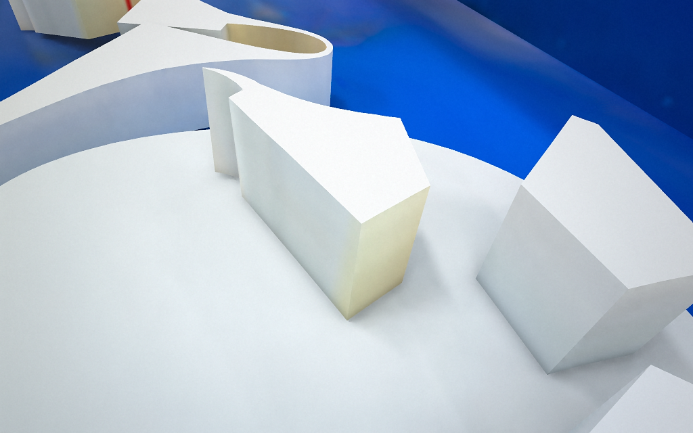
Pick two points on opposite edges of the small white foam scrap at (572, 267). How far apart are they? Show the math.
Actual size ≈ 14.3 cm
Edges: (511, 326), (657, 185)
Size in pixels = √((657 - 511)² + (326 - 185)²) = 203 px
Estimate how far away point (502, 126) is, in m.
0.763
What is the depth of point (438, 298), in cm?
35.1
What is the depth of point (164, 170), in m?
0.444
